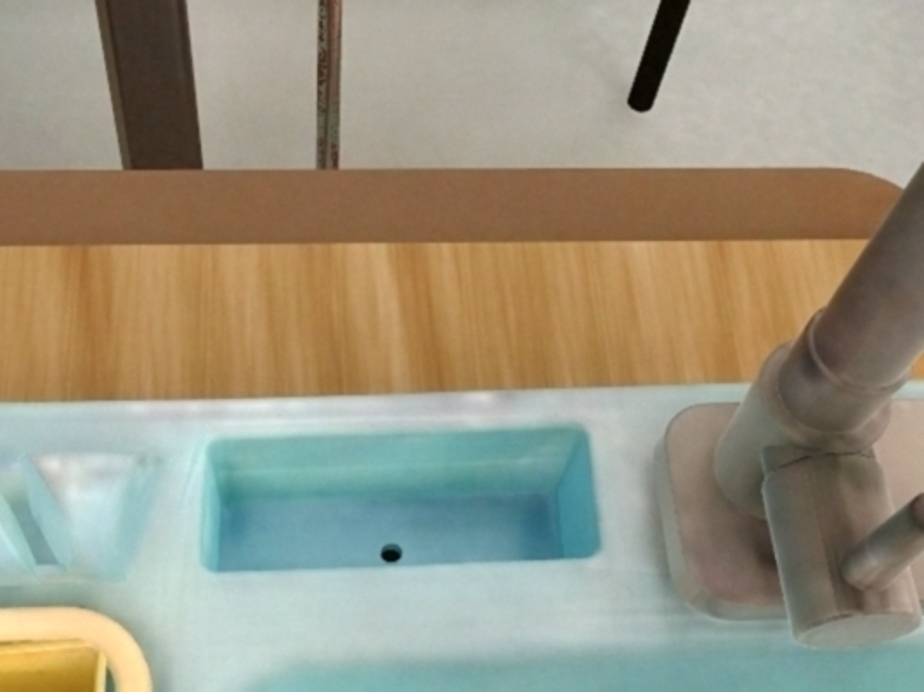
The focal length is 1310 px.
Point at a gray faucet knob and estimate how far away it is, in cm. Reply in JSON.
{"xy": [820, 554], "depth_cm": 26.1}
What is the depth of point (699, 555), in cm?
30.0
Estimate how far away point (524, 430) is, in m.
0.329
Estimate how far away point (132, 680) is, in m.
0.282
